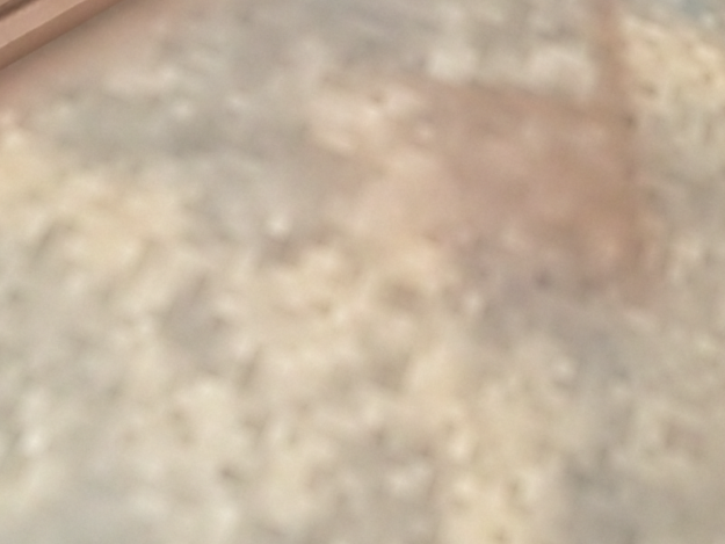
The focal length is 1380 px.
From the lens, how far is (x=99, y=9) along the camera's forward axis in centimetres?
36.7

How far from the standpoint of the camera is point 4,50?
1.149 ft

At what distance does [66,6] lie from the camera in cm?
35.7

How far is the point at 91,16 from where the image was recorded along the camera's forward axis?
0.367 meters
